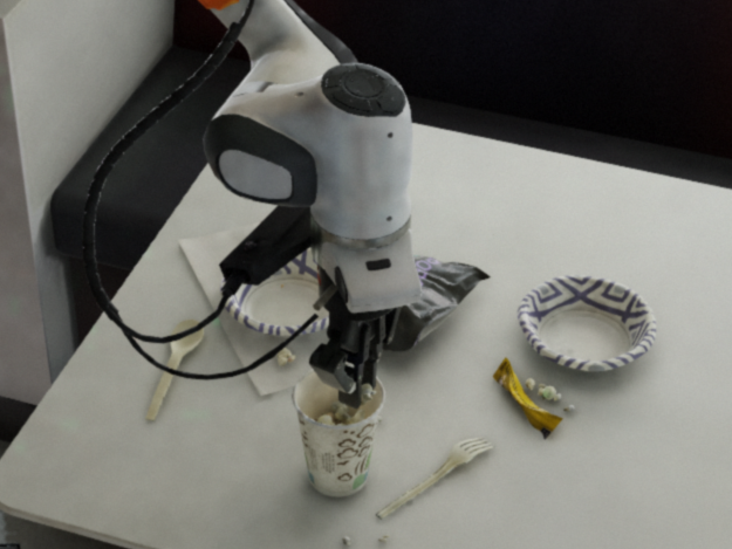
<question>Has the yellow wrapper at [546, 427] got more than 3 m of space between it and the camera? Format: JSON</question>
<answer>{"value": false}</answer>
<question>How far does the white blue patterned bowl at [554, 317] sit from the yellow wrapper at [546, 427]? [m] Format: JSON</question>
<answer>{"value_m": 0.18}</answer>
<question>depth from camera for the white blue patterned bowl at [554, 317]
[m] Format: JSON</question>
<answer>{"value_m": 1.87}</answer>
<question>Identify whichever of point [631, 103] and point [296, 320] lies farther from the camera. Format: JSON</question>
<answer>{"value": "point [631, 103]"}</answer>
